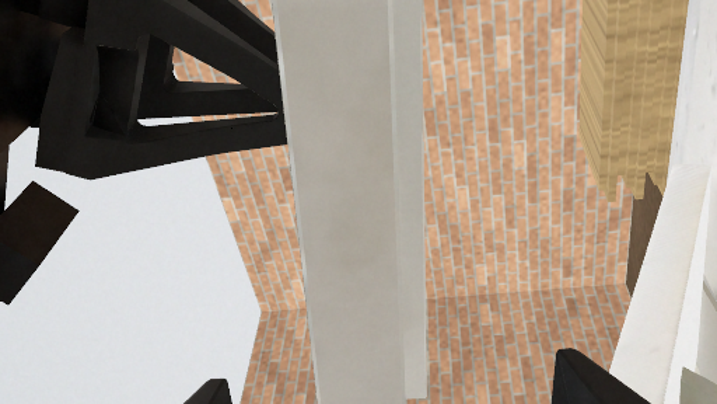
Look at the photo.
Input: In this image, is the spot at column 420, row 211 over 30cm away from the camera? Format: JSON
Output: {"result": false}
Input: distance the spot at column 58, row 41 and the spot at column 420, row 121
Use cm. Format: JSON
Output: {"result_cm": 13.2}
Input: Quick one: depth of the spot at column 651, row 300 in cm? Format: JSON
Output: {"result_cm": 24.6}
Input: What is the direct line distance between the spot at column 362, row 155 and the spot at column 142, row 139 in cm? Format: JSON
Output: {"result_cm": 12.5}
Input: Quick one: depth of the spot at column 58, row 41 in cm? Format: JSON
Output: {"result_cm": 24.4}
